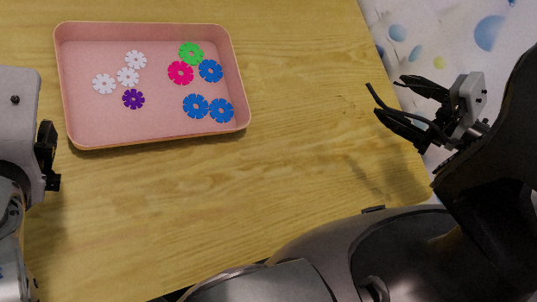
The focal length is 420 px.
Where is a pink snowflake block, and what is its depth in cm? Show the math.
Pixel: (173, 69)
Edge pixels: (168, 72), (193, 72)
Size in the image = 193 - 168 = 25 px
Real size ~ 4.0 cm
Distance from the camera = focal length * real size / size in the image = 420 * 4.0 / 25 = 67.2 cm
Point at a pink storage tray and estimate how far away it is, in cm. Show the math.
Pixel: (91, 56)
Edge pixels: (60, 87), (238, 65)
Size in the image = sqrt((238 - 60)**2 + (87 - 65)**2) = 179 px
Real size ~ 26.2 cm
Distance from the camera = focal length * real size / size in the image = 420 * 26.2 / 179 = 61.5 cm
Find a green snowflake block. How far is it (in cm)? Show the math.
Pixel: (186, 59)
Edge pixels: (178, 53), (203, 53)
Size in the image = 203 - 178 = 25 px
Real size ~ 4.2 cm
Distance from the camera = focal length * real size / size in the image = 420 * 4.2 / 25 = 70.6 cm
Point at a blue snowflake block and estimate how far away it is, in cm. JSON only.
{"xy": [224, 118], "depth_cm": 65.9}
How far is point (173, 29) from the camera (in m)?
0.648
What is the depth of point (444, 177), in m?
0.239
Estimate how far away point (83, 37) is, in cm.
59.7
